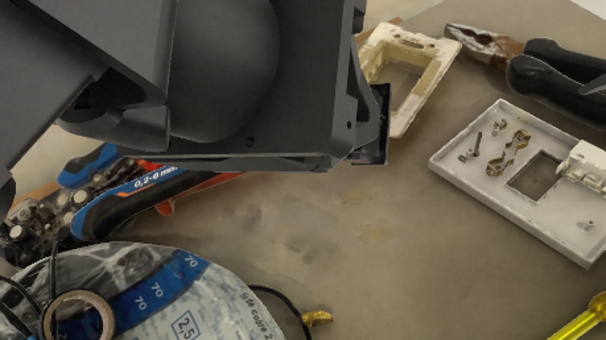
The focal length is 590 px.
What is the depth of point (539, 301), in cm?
35.9
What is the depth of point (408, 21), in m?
0.537
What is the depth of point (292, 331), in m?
0.365
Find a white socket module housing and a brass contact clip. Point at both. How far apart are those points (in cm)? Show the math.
White socket module housing: at (592, 166), depth ~ 39.6 cm
Brass contact clip: at (493, 169), depth ~ 41.2 cm
Gap across the image ~ 6.0 cm
Depth gap = 41.2 - 39.6 = 1.6 cm
Total distance = sqrt(gap across the image**2 + depth gap**2) = sqrt(6.0**2 + 1.6**2) = 6.2 cm
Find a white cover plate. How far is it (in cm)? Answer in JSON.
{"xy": [556, 214], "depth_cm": 39.2}
